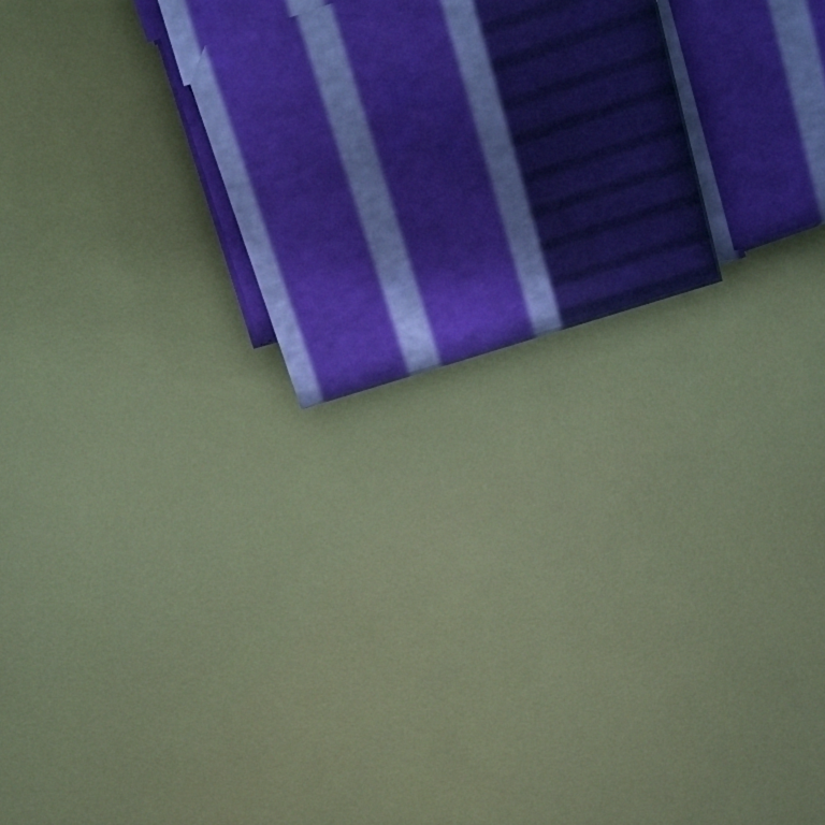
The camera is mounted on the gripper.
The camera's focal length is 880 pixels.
* **sensor-to-pixel x=107, y=422 distance:** 0.204 meters
* **left-right and up-down from the gripper axis to pixel x=59, y=106:** 0.071 meters to the left; 0.065 meters up
* **forward end effector travel left to pixel x=59, y=106:** 0.110 meters
* **lateral gap from the fingertips to pixel x=247, y=219:** 0.029 meters to the left
* **pixel x=247, y=219 range from camera:** 0.175 meters
* **in-hand camera vertical offset from the gripper axis to pixel x=247, y=219:** 0.042 meters up
